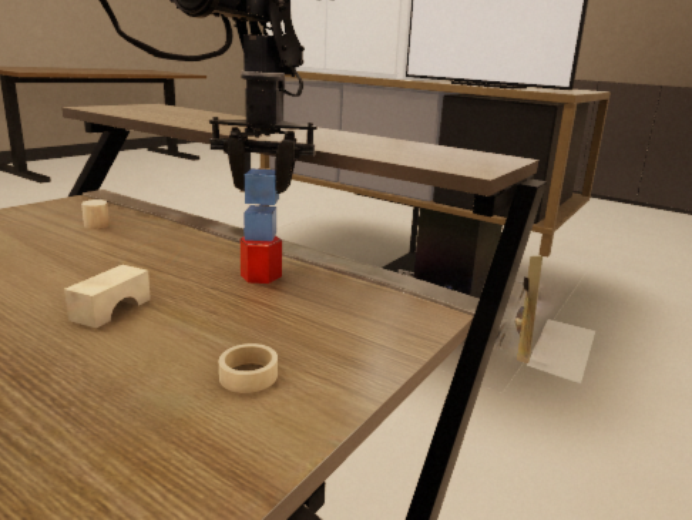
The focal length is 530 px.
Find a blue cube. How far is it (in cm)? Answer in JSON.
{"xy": [259, 191], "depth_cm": 51.4}
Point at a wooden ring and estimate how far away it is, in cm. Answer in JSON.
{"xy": [257, 354], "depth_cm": 39.2}
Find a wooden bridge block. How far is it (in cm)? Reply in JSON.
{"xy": [130, 285], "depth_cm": 45.8}
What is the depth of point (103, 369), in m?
0.377
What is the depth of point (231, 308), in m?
0.480
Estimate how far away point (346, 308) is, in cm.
49.5
